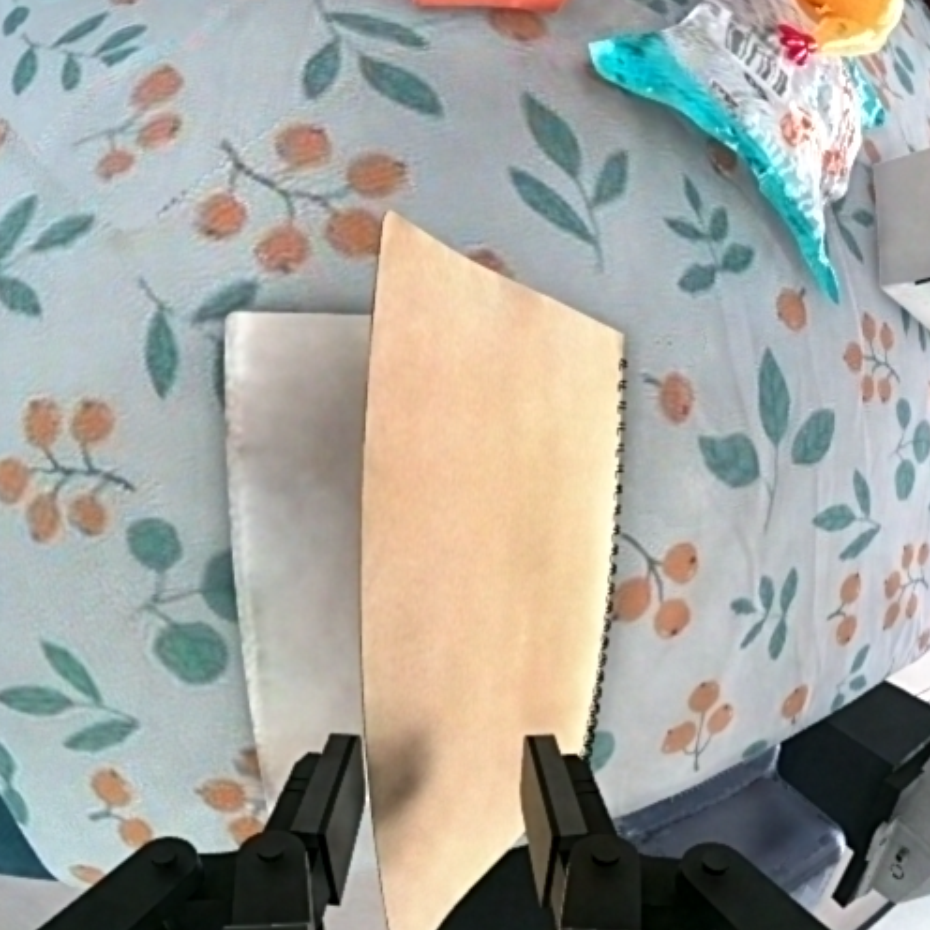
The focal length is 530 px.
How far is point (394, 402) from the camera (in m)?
0.094
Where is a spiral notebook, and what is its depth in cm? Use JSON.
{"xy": [435, 424], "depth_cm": 10.7}
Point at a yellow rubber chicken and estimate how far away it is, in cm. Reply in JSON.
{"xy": [799, 40], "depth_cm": 12.9}
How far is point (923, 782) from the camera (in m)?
0.342
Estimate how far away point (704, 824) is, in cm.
42.3
